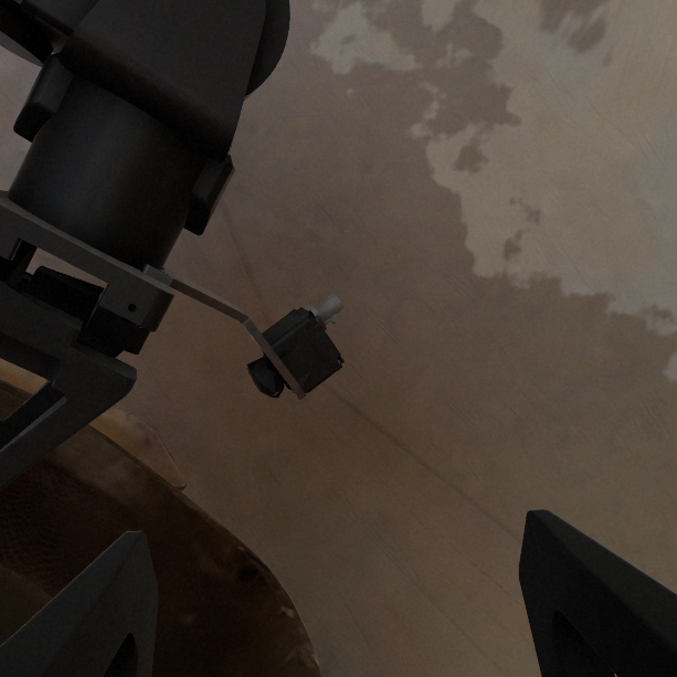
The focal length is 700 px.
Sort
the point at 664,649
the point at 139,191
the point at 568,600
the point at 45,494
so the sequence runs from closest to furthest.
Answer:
the point at 664,649, the point at 568,600, the point at 139,191, the point at 45,494

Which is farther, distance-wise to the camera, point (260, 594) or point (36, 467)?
point (36, 467)

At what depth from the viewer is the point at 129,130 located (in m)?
0.223

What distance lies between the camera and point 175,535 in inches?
14.64

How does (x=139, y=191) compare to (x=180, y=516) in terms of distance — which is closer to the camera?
(x=139, y=191)

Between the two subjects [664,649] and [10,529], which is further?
[10,529]

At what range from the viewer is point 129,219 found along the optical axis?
0.752 ft

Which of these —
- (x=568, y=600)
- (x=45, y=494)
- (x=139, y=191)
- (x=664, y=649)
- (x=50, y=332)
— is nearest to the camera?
(x=664, y=649)

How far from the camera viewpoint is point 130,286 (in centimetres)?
20.9

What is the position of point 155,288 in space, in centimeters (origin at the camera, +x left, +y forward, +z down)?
(5.5, 21.1, -1.5)

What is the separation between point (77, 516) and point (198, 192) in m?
0.216

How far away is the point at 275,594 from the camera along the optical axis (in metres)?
0.333

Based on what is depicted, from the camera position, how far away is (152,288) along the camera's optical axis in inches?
8.30

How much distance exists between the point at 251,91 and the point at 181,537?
0.241 metres

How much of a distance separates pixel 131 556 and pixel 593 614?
6.0 cm

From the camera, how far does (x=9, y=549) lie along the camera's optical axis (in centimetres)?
35.8

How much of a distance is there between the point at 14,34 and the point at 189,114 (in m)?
0.059

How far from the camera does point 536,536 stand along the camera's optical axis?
0.332 feet

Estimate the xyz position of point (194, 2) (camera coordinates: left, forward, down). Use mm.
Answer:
(43, 214, -99)

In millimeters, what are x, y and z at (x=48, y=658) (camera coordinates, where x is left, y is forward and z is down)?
(29, 67, 32)

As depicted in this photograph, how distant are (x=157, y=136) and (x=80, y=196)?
1.22 inches

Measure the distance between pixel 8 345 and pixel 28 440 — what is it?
32 mm

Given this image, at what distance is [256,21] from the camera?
22.0cm
